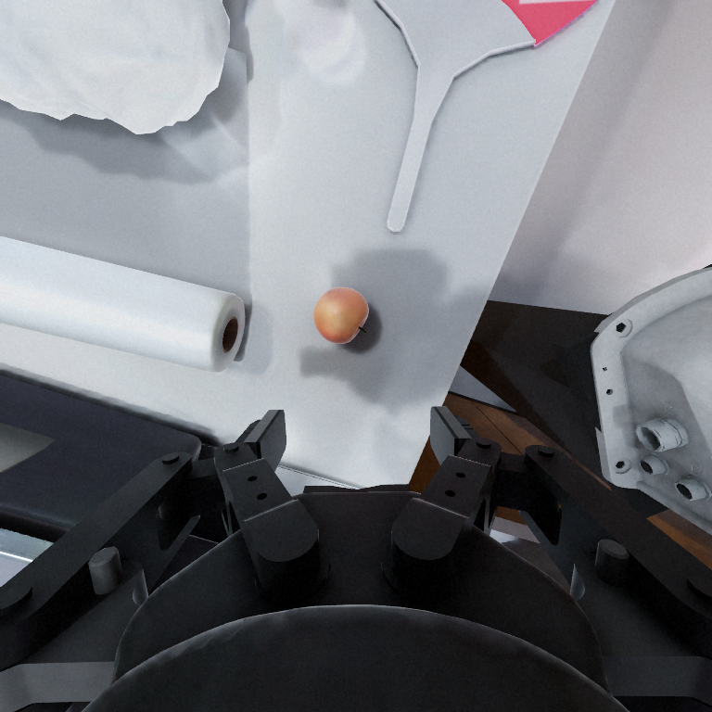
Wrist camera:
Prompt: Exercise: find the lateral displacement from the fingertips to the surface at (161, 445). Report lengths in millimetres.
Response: Roughly 168 mm left for the surface at (161, 445).

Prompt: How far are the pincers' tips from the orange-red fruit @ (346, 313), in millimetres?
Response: Approximately 98 mm.

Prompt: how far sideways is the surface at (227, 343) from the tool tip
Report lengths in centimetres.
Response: About 11 cm left.

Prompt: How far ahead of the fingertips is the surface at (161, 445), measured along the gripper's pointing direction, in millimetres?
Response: It's 89 mm.

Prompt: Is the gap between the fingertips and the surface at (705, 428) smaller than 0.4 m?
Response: yes

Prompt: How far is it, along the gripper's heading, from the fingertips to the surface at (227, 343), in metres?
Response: About 0.11 m.

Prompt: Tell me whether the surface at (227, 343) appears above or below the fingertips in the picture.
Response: The surface at (227, 343) appears above the fingertips in the picture.

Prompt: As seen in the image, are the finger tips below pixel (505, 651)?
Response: No.

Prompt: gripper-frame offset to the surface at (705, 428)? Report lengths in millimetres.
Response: Move the gripper 239 mm right, 24 mm down and 47 mm forward.

